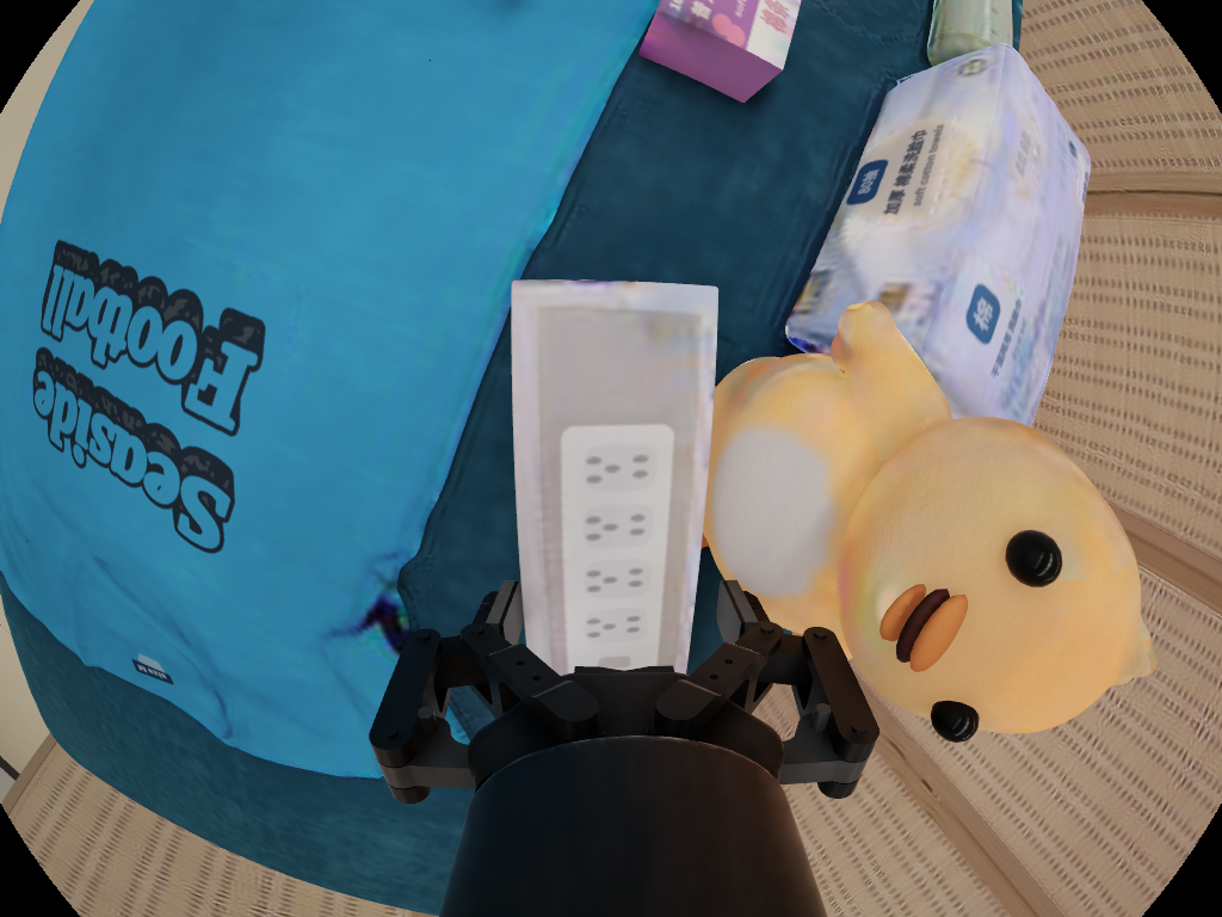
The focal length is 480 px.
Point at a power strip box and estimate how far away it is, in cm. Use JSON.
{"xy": [578, 373], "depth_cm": 17.5}
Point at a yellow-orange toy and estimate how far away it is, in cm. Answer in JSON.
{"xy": [1025, 623], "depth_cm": 7.4}
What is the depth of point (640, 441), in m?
0.187
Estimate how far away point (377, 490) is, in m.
0.232
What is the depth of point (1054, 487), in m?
0.081
